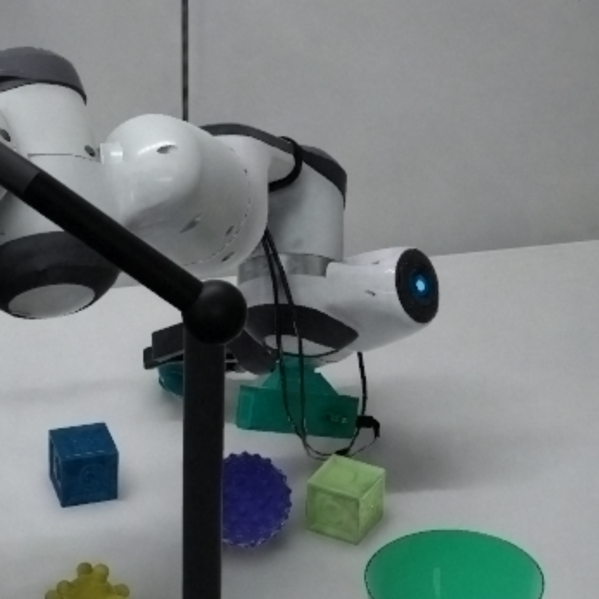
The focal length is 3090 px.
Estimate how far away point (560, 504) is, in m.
2.849
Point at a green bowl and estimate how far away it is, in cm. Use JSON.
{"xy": [489, 567], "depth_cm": 266.6}
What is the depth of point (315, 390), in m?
2.870
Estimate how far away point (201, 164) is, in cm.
242.2
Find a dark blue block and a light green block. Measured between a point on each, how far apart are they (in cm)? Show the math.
Dark blue block: pixel (94, 472), depth ≈ 284.2 cm
Light green block: pixel (358, 508), depth ≈ 277.3 cm
Offset in the image plane ≈ 24.0 cm
Depth offset = 284.2 - 277.3 = 6.9 cm
Distance = √(offset in the image plane² + depth offset²) = √(24.0² + 6.9²) = 25.0 cm
